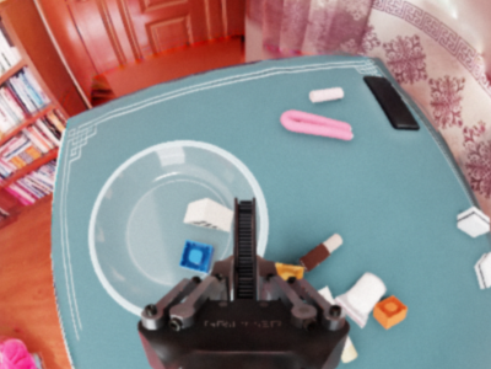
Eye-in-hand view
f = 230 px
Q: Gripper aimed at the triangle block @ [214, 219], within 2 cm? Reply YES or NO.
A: NO
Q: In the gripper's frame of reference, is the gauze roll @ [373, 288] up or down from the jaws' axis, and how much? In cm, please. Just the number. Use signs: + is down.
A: 5.4
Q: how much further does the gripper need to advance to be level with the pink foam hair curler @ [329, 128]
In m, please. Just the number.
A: 0.155
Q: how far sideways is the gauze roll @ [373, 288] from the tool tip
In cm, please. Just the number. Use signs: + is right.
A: 14.7
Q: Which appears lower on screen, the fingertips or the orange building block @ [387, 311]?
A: the orange building block @ [387, 311]
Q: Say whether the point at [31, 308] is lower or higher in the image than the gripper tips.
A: lower
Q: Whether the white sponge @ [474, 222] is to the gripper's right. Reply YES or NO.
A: YES
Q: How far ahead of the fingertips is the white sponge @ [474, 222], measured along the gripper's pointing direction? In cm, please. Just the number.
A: 4.6
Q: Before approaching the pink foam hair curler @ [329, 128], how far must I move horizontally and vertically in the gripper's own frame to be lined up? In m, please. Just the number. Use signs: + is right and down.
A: 0.134, -0.145
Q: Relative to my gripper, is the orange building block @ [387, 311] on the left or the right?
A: right
